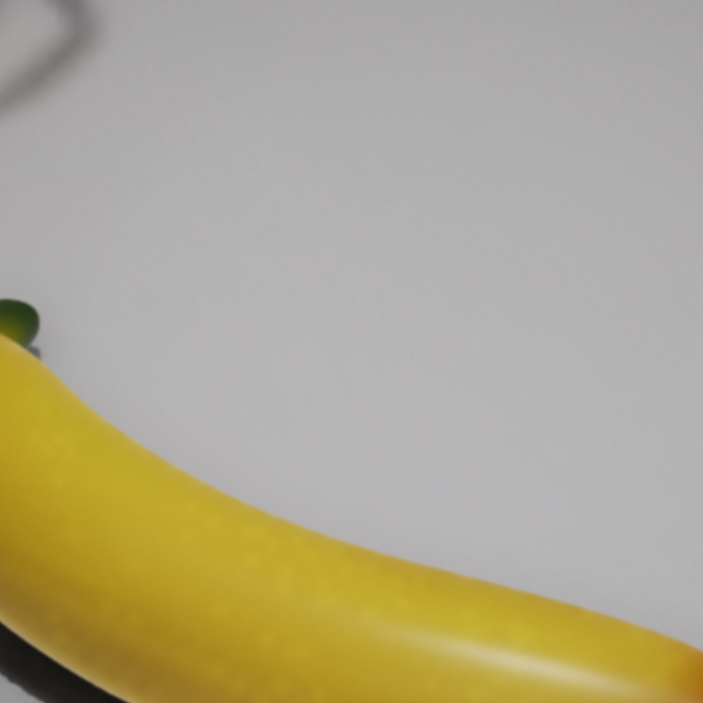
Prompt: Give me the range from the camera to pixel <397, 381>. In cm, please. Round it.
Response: approx. 66 cm

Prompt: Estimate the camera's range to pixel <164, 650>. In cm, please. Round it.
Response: approx. 57 cm

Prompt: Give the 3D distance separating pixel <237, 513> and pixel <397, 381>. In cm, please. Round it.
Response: approx. 9 cm

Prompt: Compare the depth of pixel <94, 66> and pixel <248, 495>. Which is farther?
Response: pixel <94, 66>

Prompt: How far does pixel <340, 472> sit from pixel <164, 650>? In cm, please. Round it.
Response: approx. 8 cm

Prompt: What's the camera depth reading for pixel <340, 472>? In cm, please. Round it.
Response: approx. 64 cm

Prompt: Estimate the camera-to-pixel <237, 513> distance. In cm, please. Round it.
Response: approx. 57 cm

